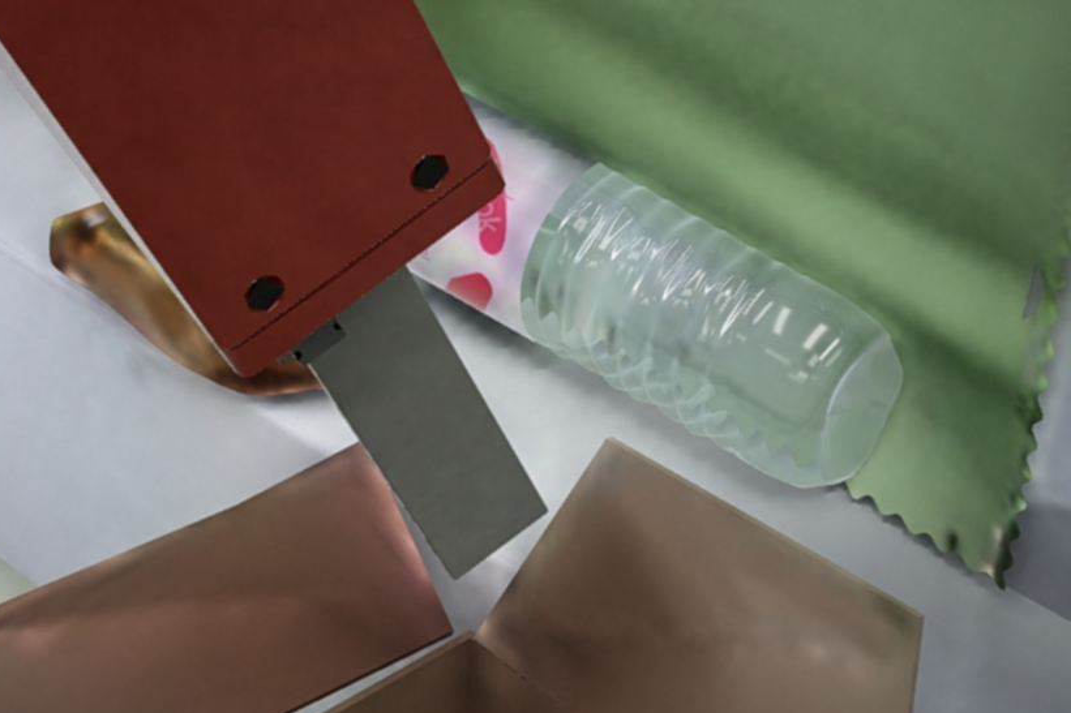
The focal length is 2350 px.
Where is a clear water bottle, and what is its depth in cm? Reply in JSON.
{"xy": [681, 344], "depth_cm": 62.3}
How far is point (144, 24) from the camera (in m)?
0.261
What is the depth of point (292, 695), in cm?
59.2
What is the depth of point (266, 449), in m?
0.680
